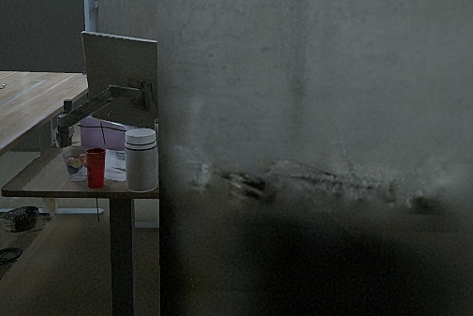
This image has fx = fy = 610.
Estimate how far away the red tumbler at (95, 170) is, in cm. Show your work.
Physical size ≈ 14.3 cm
Opposite edges: (95, 148), (95, 188)
Size in pixels = 188 - 148 = 40 px
Depth = focal length * physical size / size in pixels = 610 * 14.3 / 40 = 218.1 cm
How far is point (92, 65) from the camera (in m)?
2.497
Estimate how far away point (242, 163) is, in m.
2.125
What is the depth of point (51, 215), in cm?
362.6
